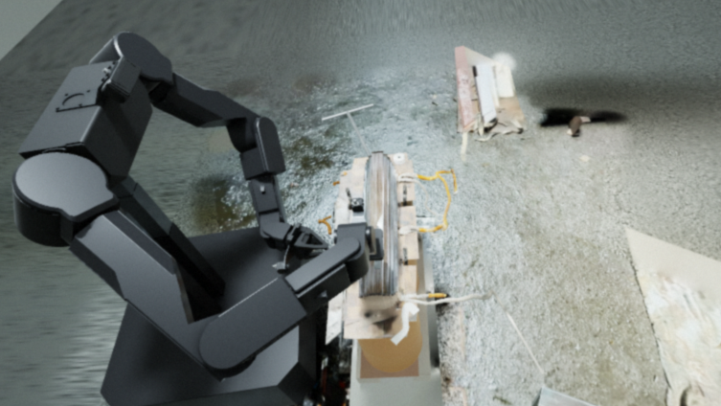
Going by depth from the camera, is the spot at (120, 257) the nearer one relative to the spot at (417, 225)? Format: JSON
=> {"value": true}
Going by depth from the camera, is the spot at (59, 227) the nearer one relative to the spot at (130, 361)? Format: JSON
=> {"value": true}
Going by depth from the camera, is the spot at (114, 92) the nearer one relative to the spot at (119, 378)? Format: JSON
=> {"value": true}
What is the distance between the camera and the spot at (336, 290)? Give it in millimeters. Format: JSON
=> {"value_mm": 776}
What's the length of the vector from the spot at (59, 227) to the spot at (130, 361)? Give it in millimeters. Format: JSON
=> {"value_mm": 829}
